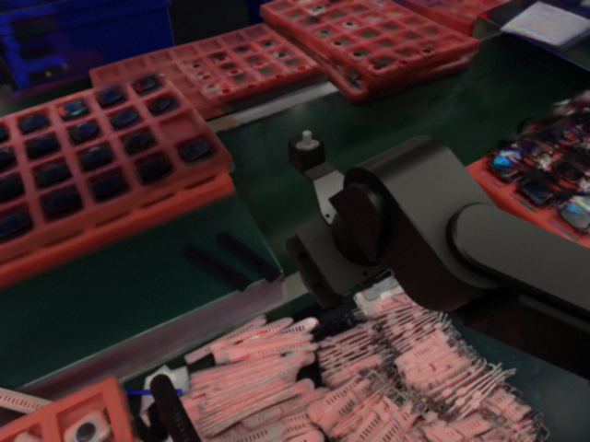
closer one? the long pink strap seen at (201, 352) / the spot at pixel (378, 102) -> The long pink strap seen at (201, 352)
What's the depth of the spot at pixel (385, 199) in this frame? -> 0.277 meters
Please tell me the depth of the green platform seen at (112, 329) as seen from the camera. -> 0.568 meters
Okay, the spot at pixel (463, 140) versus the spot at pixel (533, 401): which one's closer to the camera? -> The spot at pixel (533, 401)
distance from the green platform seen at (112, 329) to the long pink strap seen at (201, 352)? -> 0.121 meters
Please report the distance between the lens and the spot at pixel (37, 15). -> 1.416 meters
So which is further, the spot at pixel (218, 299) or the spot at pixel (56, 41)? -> The spot at pixel (56, 41)
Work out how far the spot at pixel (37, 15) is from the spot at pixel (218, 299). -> 1.321 meters
